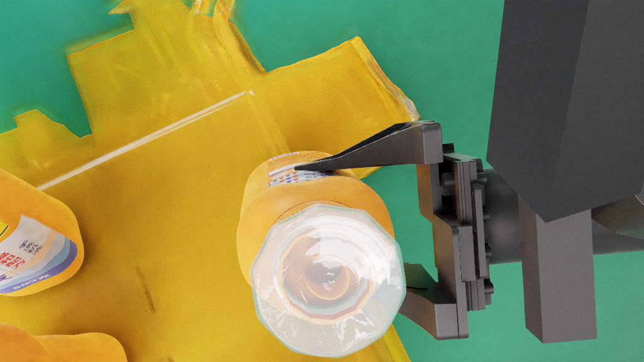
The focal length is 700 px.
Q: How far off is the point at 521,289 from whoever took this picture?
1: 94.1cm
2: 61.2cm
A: 2
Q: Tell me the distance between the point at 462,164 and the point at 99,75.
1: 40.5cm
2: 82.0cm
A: 1
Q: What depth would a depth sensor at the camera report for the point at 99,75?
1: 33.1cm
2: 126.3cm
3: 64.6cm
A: 3
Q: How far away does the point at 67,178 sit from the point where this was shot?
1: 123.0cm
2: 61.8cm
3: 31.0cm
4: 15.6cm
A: 2
